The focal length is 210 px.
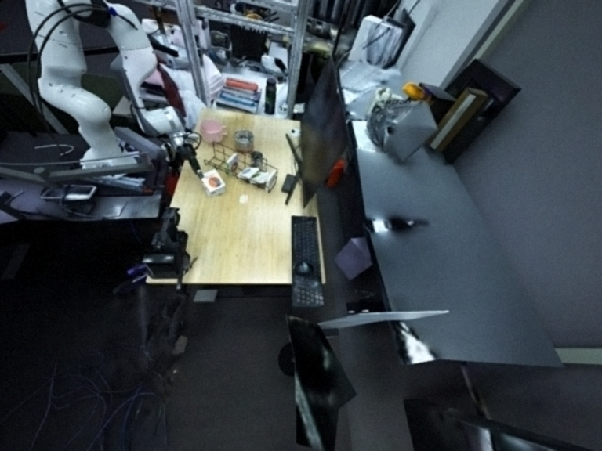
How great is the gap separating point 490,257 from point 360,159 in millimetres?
1028

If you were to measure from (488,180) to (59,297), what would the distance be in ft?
9.94

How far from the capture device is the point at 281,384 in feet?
4.51

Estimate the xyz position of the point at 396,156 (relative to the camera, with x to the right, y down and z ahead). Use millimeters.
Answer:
(700, -510, 1550)

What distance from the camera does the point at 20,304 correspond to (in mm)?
1342

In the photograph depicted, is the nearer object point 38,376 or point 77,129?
point 38,376

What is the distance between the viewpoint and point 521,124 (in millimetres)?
1316

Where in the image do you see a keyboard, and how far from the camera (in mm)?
(310,254), 971 mm

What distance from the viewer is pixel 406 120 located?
1.39 meters

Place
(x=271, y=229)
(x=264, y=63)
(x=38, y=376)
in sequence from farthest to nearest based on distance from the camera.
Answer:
1. (x=264, y=63)
2. (x=38, y=376)
3. (x=271, y=229)

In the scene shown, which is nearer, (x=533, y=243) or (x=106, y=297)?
(x=533, y=243)

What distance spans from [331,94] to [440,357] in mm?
1312

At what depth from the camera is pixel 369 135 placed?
1.72m

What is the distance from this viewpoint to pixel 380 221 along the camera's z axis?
1.29 metres

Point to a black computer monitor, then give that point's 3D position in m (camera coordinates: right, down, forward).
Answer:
(326, 138), at (0.117, -0.399, 0.972)

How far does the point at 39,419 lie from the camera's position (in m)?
1.12

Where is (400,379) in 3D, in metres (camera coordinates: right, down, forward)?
(0.716, 1.104, 1.512)

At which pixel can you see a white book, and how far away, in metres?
(215, 180), 1.101 metres

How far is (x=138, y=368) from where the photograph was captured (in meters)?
1.29

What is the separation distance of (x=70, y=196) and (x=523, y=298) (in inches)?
93.98
